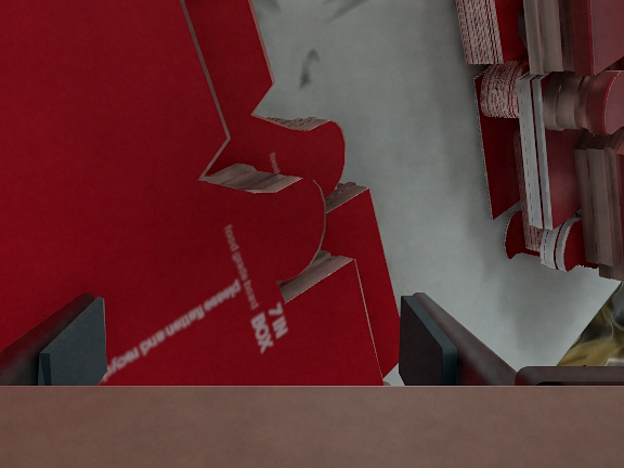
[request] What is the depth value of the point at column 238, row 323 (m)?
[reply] 0.239 metres
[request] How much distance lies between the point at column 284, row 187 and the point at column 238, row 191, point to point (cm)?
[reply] 2.1 centimetres
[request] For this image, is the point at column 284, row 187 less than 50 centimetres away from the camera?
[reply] Yep
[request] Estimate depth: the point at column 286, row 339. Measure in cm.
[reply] 25.7 centimetres
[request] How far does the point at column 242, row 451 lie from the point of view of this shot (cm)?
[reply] 6.3 centimetres
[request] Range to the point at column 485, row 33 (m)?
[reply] 0.429 metres
